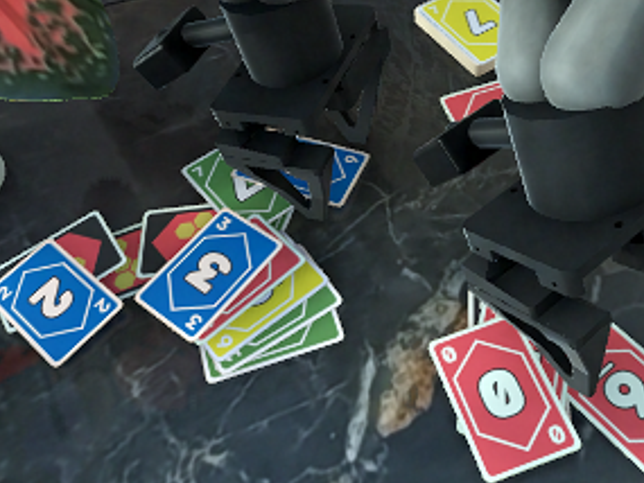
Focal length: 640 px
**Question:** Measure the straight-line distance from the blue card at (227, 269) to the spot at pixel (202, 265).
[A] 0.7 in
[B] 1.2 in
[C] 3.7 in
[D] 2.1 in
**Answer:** [A]

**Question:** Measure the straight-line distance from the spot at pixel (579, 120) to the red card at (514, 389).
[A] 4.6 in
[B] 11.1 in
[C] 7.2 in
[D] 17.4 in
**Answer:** [C]

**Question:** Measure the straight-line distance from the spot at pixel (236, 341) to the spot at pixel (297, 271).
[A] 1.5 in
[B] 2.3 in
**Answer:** [B]

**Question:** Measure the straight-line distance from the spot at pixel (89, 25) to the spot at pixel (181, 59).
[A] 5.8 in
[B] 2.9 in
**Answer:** [B]

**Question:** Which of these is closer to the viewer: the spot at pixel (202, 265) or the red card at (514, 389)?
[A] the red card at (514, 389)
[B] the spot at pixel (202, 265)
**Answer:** [A]

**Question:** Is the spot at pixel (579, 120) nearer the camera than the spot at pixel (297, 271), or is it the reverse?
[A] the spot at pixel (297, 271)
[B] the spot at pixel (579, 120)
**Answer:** [B]

